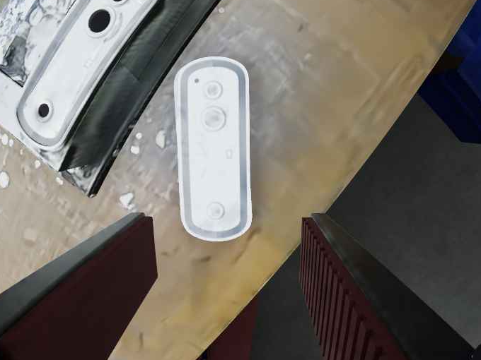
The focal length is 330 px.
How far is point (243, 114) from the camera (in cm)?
16.4
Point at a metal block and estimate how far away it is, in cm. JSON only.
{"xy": [89, 54], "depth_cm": 12.5}
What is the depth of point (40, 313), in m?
0.040
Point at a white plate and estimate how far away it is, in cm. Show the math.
Pixel: (216, 163)
Opposite edges: (212, 56), (214, 241)
Size in the image = √((214 − 212)² + (241 − 56)²) = 185 px
True size ≈ 9.9 cm
Depth = focal length × true size / size in the image = 330 × 9.9 / 185 = 17.7 cm
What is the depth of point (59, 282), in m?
0.049
